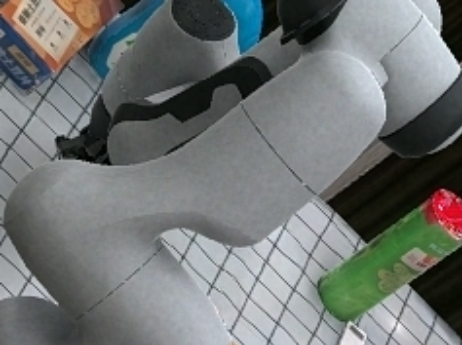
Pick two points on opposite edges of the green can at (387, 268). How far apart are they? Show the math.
Physical size: about 6.6 cm
Opposite edges: (369, 241), (401, 287)
Size in the image = sqrt((401 - 369)^2 + (287 - 241)^2) = 56 px
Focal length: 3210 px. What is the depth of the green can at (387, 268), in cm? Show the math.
Distance from the camera = focal length * physical size / size in the image = 3210 * 6.6 / 56 = 378.3 cm
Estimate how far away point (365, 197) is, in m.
4.591
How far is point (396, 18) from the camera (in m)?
2.970
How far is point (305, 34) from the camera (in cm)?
296.3
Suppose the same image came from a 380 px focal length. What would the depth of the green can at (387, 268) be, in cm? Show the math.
Distance from the camera = focal length * physical size / size in the image = 380 * 6.6 / 56 = 44.8 cm
